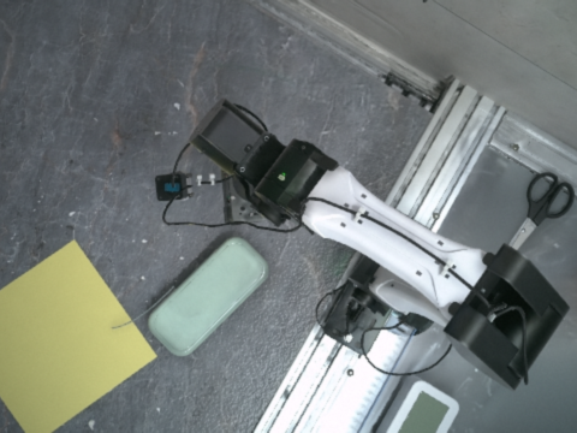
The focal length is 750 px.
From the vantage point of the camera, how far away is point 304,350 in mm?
1053

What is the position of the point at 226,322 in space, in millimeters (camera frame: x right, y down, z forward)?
(-86, 149, 1048)

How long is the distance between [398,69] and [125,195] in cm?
44.9

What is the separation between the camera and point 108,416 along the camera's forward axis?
3.372 feet

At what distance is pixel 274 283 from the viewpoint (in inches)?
41.62

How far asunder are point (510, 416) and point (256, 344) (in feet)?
1.243

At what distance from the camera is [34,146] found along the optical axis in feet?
3.441

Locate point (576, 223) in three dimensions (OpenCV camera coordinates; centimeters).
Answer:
(42.5, 1.0, 109.0)

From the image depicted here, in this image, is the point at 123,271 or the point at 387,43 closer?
the point at 123,271

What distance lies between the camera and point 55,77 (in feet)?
3.470

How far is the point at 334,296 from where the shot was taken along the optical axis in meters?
1.061

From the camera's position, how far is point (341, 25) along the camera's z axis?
3.723 feet

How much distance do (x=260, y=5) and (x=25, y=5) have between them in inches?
13.02

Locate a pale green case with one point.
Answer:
(210, 307)

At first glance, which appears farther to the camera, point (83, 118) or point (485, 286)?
point (83, 118)

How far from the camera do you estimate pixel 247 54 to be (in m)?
1.078

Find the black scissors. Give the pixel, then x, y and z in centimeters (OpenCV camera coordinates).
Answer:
[537,214], at (36.3, -0.3, 107.7)

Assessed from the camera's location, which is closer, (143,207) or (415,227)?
(415,227)

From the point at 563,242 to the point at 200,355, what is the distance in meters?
0.551
